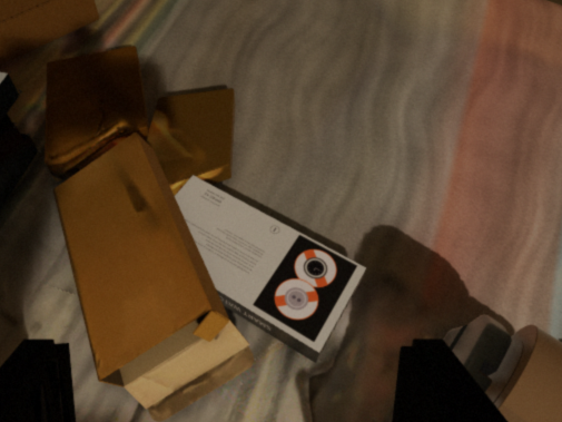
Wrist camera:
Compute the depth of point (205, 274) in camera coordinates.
~389 mm
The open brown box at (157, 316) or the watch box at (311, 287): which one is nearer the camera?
the open brown box
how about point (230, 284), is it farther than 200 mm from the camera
yes
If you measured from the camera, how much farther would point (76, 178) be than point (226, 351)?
~77 mm
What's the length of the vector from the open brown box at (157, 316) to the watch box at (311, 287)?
~142 mm
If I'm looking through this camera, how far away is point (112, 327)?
~369 mm
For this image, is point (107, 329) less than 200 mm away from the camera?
no
